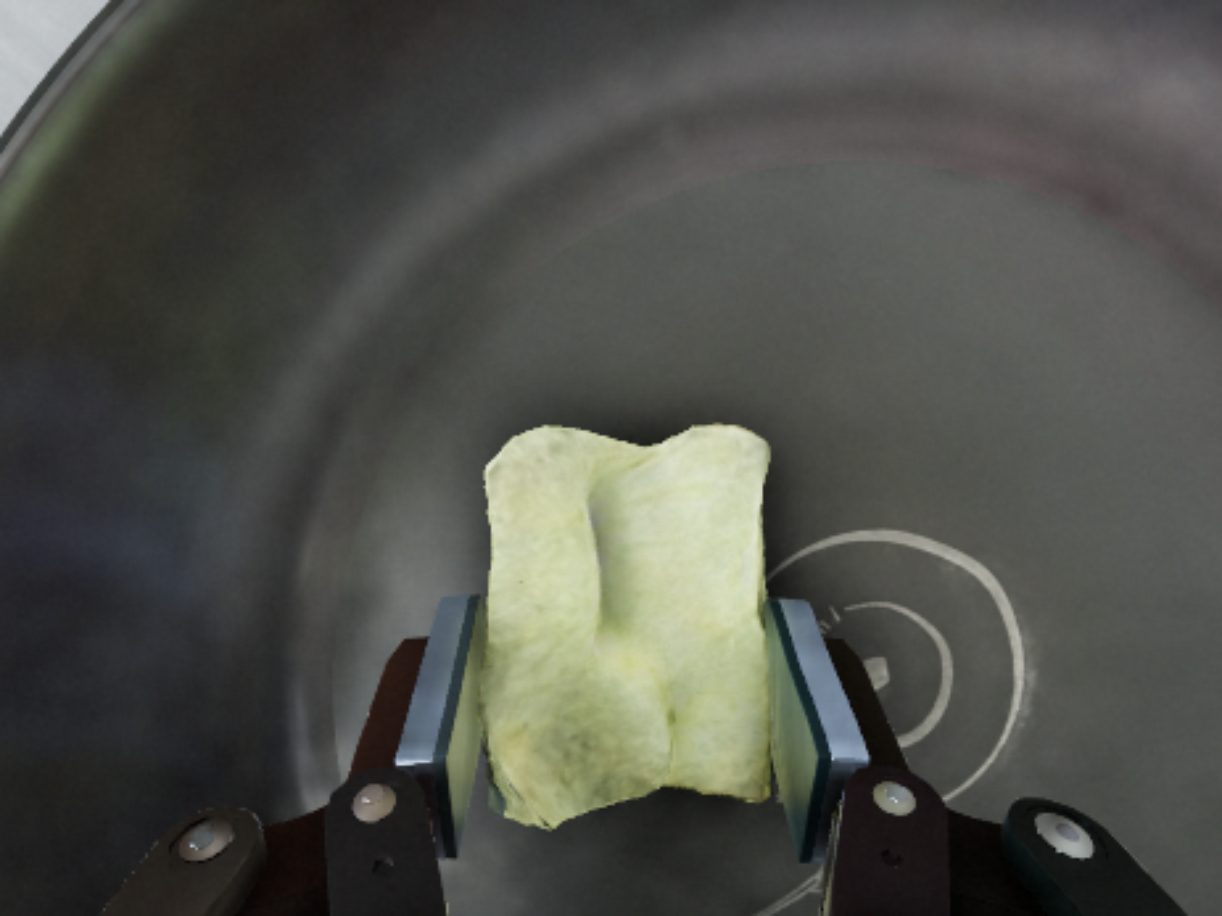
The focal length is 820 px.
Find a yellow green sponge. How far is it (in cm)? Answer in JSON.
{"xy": [634, 690], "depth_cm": 13.6}
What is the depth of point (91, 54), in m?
0.110
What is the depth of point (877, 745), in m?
0.116
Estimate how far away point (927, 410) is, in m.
0.162
